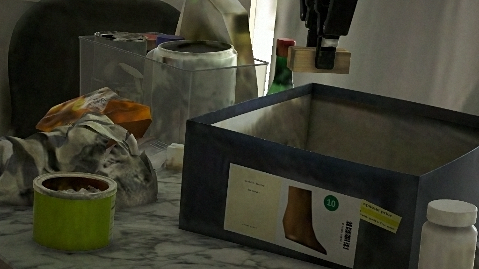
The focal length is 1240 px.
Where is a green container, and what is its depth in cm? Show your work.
Position in the image: (77, 230)
Endpoints: (33, 211), (114, 213)
Apparent size = sqrt((114 - 33)**2 + (213 - 211)**2) = 81 px
Real size ~ 8.1 cm
Depth = focal length * real size / apparent size = 1240 * 8.1 / 81 = 124.0 cm
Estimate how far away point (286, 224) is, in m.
1.28
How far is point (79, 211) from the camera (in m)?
1.23
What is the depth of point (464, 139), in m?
1.49
